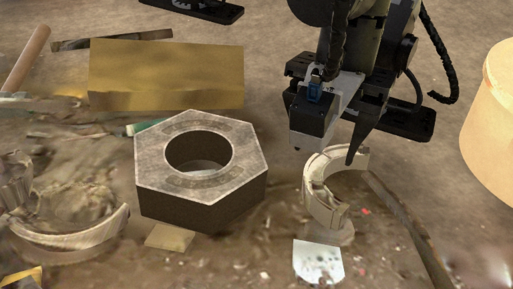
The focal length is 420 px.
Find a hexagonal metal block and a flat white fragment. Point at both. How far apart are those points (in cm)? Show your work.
Hexagonal metal block: at (172, 149), depth ≈ 46.2 cm
Flat white fragment: at (326, 271), depth ≈ 39.1 cm
Difference in the image plane ≈ 19.2 cm
Depth difference = 46.2 − 39.1 = 7.1 cm
Distance = √(difference in the image plane² + depth difference²) = √(19.2² + 7.1²) = 20.5 cm
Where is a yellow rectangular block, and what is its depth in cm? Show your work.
Pixel: (186, 83)
Opposite edges: (88, 74), (244, 74)
Span in the image = 244 − 88 = 156 px
True span ≈ 20.8 cm
Depth = focal length × true span / span in the image = 420 × 20.8 / 156 = 56.0 cm
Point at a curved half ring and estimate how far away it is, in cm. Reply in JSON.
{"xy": [314, 202], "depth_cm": 42.2}
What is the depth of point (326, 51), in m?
0.392
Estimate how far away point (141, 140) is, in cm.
44.8
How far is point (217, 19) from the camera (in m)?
0.763
